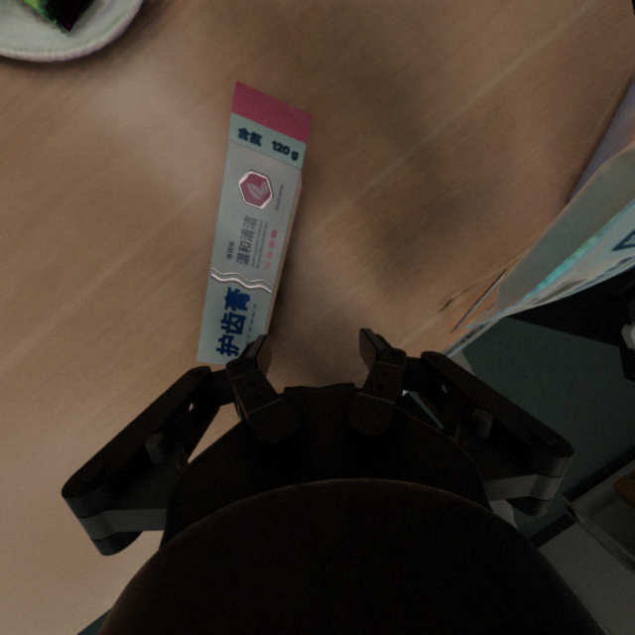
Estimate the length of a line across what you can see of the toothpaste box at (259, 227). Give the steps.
Real size ≈ 6.2 cm
Opposite edges: (216, 220), (290, 232)
Size in the image = √((290 - 216)² + (232 - 220)²) = 75 px
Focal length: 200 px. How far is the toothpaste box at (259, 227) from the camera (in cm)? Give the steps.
Depth = focal length · real size / size in the image = 200 · 6.2 / 75 = 16.5 cm
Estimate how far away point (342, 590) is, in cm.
1.7
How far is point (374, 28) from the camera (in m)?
0.175
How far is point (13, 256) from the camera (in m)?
0.178
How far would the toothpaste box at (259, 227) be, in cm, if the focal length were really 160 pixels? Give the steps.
Depth = focal length · real size / size in the image = 160 · 6.2 / 75 = 13.2 cm
